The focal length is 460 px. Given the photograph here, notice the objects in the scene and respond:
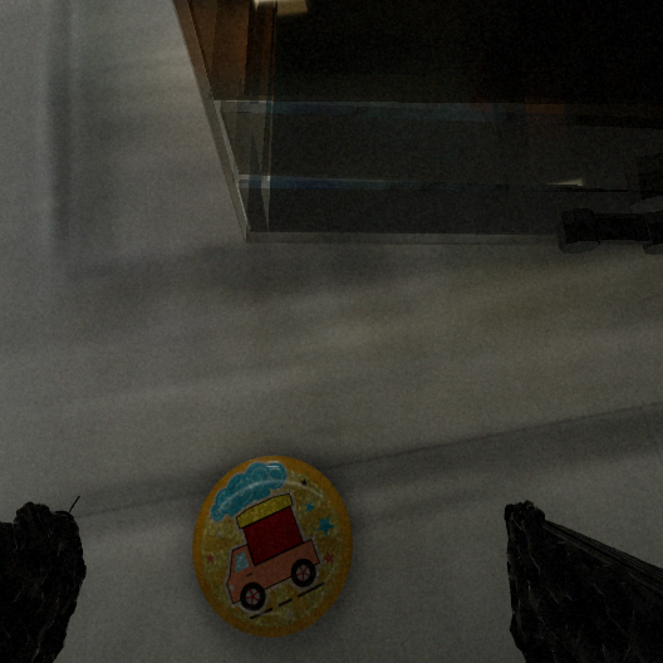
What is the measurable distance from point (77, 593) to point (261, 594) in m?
0.06

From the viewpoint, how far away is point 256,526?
127 mm

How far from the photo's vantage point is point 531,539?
71 millimetres

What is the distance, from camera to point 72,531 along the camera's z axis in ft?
0.24

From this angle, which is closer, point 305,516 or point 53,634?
point 53,634

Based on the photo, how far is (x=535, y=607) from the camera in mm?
71

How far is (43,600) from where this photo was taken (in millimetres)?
68

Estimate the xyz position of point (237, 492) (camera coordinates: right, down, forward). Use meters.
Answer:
(-0.026, 0.044, 0.129)

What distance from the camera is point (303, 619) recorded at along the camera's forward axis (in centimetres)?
12.5

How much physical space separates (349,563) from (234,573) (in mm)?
30

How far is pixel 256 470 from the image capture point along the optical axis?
0.13 metres

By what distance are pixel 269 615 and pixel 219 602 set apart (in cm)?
1.3

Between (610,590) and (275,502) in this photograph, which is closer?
(610,590)

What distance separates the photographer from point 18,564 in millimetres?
62

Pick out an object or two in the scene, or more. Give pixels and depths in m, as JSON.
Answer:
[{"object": "round yellow cartoon badge", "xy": [283, 529], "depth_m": 0.127}]

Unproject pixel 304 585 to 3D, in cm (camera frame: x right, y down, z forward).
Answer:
(-0.8, 6.5, 12.5)

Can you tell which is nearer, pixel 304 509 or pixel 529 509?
pixel 529 509
